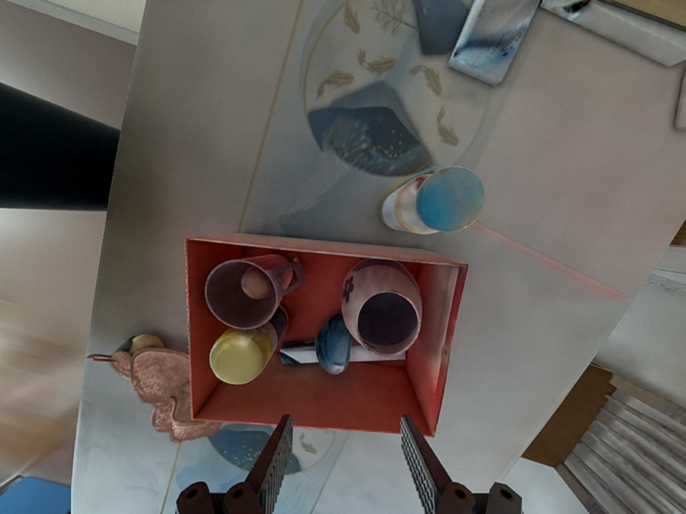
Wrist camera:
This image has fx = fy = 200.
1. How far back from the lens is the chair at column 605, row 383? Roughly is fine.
65 centimetres
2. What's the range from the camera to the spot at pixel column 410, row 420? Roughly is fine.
14 centimetres
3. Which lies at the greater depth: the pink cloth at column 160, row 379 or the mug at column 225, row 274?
the pink cloth
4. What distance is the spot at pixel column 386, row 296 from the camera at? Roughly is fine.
30 centimetres
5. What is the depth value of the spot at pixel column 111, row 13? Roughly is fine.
75 centimetres
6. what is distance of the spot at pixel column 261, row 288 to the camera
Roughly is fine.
23 centimetres
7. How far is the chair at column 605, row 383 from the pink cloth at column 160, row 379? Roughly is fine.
119 centimetres
